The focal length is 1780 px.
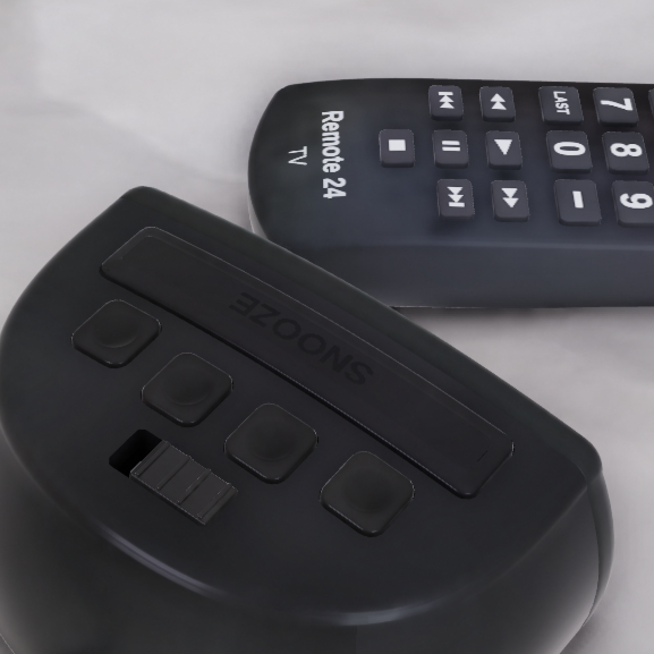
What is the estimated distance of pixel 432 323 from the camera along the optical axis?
0.33 metres

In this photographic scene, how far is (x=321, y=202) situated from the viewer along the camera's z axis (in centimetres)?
32.5

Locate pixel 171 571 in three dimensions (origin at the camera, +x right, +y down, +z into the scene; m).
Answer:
(-0.021, 0.033, 0.237)

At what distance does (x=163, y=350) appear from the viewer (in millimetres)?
260

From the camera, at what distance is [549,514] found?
0.25 metres

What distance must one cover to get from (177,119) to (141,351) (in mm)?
109

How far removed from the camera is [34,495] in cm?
24.9

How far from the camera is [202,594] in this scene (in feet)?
0.77

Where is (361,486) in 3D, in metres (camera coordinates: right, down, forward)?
(0.005, 0.022, 0.245)

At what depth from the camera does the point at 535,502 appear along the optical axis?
247mm

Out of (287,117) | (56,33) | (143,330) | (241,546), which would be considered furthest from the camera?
(56,33)

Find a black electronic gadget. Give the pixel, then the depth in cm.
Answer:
[179,373], 25.7 cm

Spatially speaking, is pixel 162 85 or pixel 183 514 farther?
pixel 162 85

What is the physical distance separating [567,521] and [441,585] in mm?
24

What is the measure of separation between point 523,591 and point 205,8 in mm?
177

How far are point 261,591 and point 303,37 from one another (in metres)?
0.17

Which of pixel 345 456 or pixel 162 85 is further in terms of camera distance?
pixel 162 85

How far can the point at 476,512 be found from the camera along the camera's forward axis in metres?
0.24
